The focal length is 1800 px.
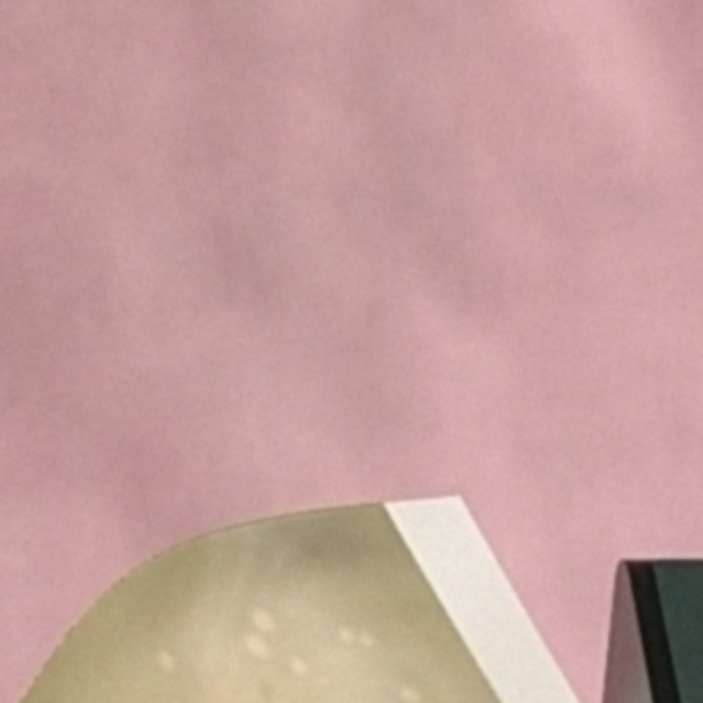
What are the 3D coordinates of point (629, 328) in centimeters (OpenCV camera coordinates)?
(4.1, -0.3, 26.5)

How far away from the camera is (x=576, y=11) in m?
0.26

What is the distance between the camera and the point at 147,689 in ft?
0.36

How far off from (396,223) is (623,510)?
5.6cm

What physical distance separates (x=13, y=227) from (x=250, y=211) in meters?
0.03

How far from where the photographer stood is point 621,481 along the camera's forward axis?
267 mm

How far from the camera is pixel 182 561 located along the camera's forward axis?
10.6cm

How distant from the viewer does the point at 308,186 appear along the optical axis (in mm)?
246

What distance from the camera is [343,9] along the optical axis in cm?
24.6

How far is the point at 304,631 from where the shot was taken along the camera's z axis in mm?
109

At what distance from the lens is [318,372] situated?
0.25 metres

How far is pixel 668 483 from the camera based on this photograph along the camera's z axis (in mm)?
269

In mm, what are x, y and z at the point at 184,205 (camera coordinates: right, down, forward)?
(-22, -20, 240)

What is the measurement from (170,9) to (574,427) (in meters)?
0.08

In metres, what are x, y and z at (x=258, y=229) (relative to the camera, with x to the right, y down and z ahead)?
(-0.013, -0.017, 0.244)

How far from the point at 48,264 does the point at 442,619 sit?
136 mm
